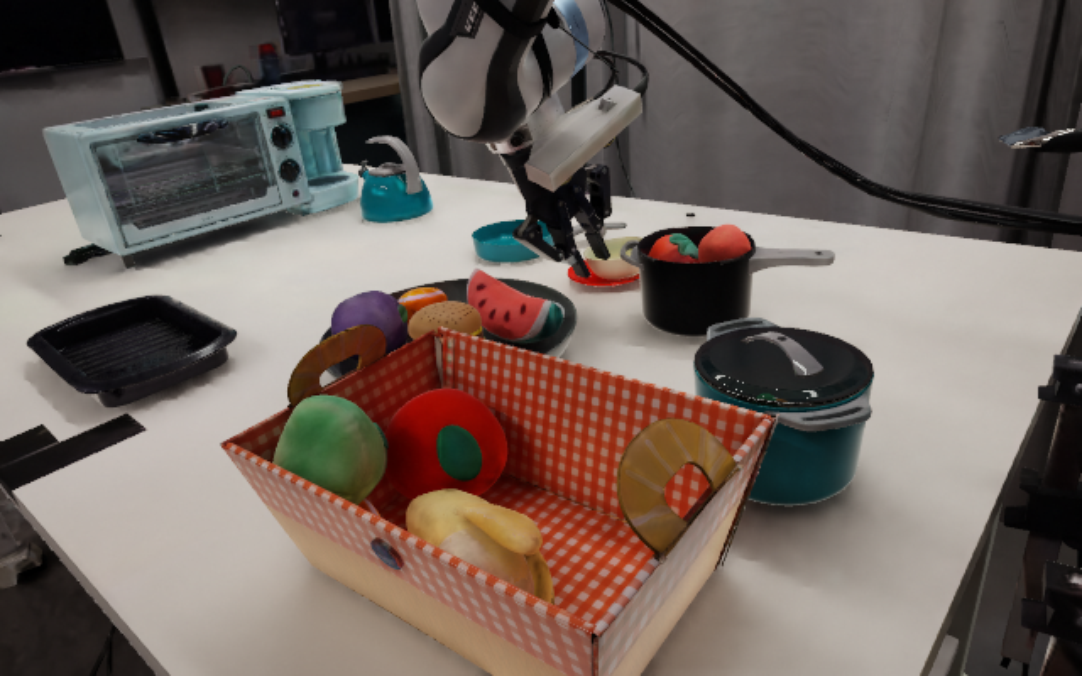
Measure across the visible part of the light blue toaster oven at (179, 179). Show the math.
True size ≈ 46.0 cm
Edge pixels: (67, 201), (339, 150)
Apparent size = √((339 − 67)² + (201 − 150)²) = 277 px
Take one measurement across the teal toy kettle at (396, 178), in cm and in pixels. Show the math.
True size ≈ 10.0 cm
Edge pixels: (363, 180), (422, 178)
Apparent size = √((422 − 363)² + (180 − 178)²) = 59 px
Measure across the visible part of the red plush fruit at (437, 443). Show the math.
True size ≈ 7.4 cm
Edge pixels: (388, 446), (505, 440)
Apparent size = √((505 − 388)² + (446 − 440)²) = 117 px
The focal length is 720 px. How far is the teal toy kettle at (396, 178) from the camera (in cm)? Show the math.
Depth = focal length × true size / apparent size = 720 × 10.0 / 59 = 122.0 cm
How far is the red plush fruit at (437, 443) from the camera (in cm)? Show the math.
Depth = focal length × true size / apparent size = 720 × 7.4 / 117 = 45.5 cm
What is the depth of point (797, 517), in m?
0.463
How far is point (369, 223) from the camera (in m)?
1.195
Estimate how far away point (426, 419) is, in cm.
45.4
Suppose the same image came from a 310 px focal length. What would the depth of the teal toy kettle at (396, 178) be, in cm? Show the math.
Depth = focal length × true size / apparent size = 310 × 10.0 / 59 = 52.5 cm
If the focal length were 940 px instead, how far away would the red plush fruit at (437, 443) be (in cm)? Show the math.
Depth = focal length × true size / apparent size = 940 × 7.4 / 117 = 59.5 cm
